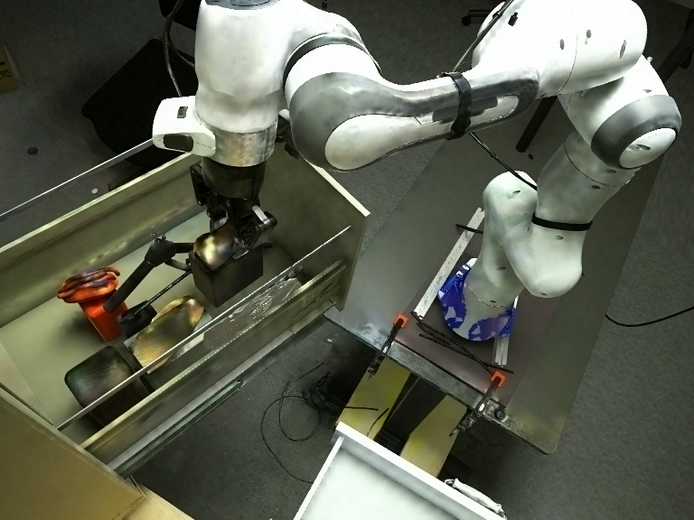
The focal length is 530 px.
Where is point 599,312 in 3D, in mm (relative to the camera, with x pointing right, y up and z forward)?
(640, -134, 1355)

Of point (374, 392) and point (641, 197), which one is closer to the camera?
point (641, 197)

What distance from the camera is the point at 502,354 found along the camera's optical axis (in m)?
1.221

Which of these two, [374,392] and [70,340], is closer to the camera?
[70,340]

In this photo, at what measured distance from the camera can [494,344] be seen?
1250 millimetres

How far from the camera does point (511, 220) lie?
0.950 metres

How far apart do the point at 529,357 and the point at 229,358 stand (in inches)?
29.88

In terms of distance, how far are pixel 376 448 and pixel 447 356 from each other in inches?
11.82

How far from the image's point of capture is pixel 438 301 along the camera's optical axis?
4.265 ft

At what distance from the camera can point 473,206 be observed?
148.5 cm

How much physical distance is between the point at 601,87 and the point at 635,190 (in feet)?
3.579

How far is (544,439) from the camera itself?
1168mm

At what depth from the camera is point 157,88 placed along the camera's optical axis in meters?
2.019

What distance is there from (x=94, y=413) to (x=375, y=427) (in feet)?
3.882

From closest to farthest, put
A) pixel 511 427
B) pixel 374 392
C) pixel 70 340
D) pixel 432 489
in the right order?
1. pixel 70 340
2. pixel 432 489
3. pixel 511 427
4. pixel 374 392

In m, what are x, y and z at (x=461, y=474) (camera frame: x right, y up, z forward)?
(0.380, -0.714, 1.780)

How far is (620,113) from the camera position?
632 mm
